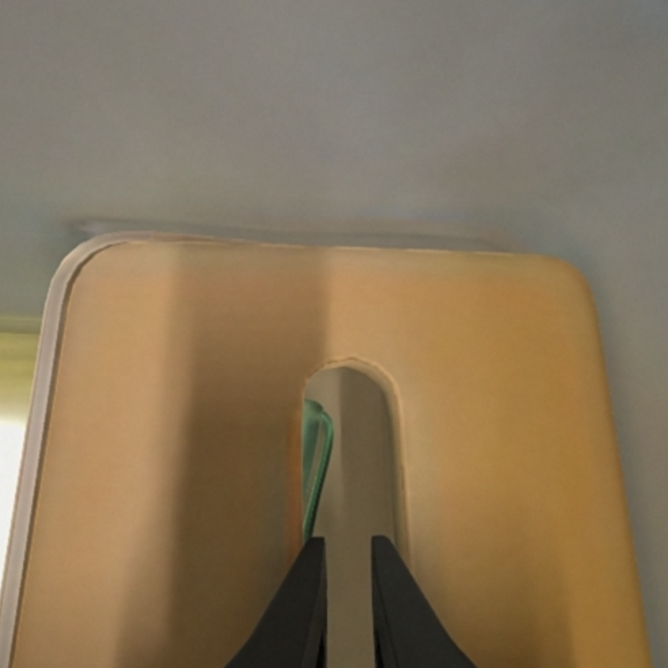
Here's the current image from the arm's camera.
Query: is the camera less than 5 cm away from the point at <580, 619>
Return a boolean.
Result: False
Query: what depth is the point at <454, 329> at
(Unit: cm)
Result: It's roughly 11.4 cm from the lens.
Query: Estimate depth: the point at <190, 542>. (Unit: cm)
Result: Roughly 9.5 cm from the viewpoint.
Query: Is the camera more than 20 cm away from the point at <481, 527>? Return a boolean.
Result: False
Query: camera to the point at <599, 509> distance pls
(Unit: cm)
Result: I'd estimate 11.1 cm.
Query: Looking at this photo, what's the depth of the point at <394, 450> in cm?
Result: 11.0 cm, roughly.
Query: What's the depth of the point at <97, 463> in this frame in cm?
Result: That's 9.5 cm.
